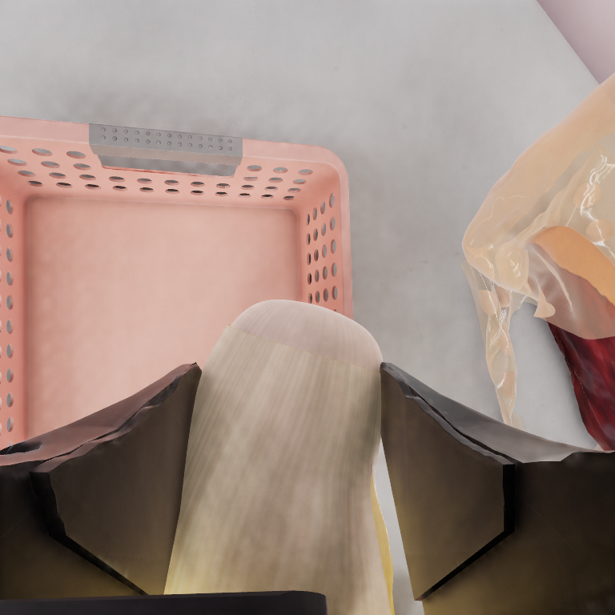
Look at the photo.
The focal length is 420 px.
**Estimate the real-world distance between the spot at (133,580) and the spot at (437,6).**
about 47.5 cm

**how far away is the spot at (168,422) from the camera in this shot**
about 10.9 cm

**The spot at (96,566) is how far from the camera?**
about 7.6 cm

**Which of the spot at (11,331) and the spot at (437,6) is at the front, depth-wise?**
the spot at (11,331)

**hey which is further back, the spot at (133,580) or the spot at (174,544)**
the spot at (174,544)

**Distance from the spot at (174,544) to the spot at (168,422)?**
about 3.9 cm

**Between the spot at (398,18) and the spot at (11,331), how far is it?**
about 39.6 cm

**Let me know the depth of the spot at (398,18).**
about 37.6 cm

